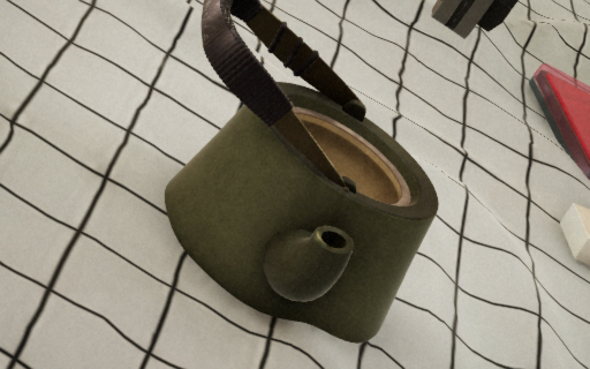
the dark green kettle at column 312, row 167 or pixel column 422, row 263 in front: the dark green kettle at column 312, row 167
pixel column 551, row 137 or pixel column 285, row 300 in front: pixel column 285, row 300
pixel column 445, row 22 or pixel column 519, row 23 in front: pixel column 445, row 22
pixel column 560, row 4 or pixel column 28, row 203 in front: pixel column 28, row 203
true distance pixel column 560, row 4 to the dark green kettle at column 312, row 167: 64.7 centimetres
distance from pixel column 422, row 263 to pixel column 519, row 23: 39.8 centimetres
